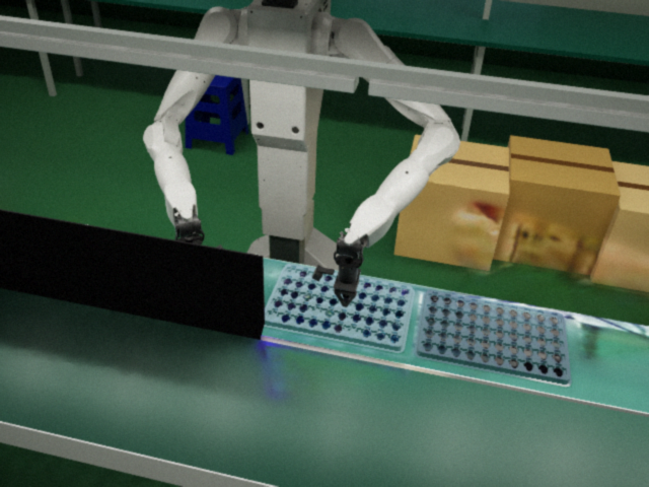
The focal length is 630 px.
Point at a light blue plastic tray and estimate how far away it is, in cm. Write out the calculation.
Position in the image: (276, 315)
Opposite edges: (271, 293), (409, 320)
Size in the image = sqrt((409 - 271)^2 + (320 - 293)^2) = 141 px
True size ≈ 43.2 cm
Depth = focal length * true size / size in the image = 630 * 43.2 / 141 = 193.0 cm
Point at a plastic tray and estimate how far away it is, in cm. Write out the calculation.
Position in the image: (546, 346)
Opposite edges: (418, 323), (568, 350)
Size in the image = sqrt((568 - 418)^2 + (350 - 323)^2) = 152 px
True size ≈ 43.4 cm
Depth = focal length * true size / size in the image = 630 * 43.4 / 152 = 179.9 cm
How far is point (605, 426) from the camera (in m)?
1.607
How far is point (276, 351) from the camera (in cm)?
176.7
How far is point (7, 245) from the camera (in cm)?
180.4
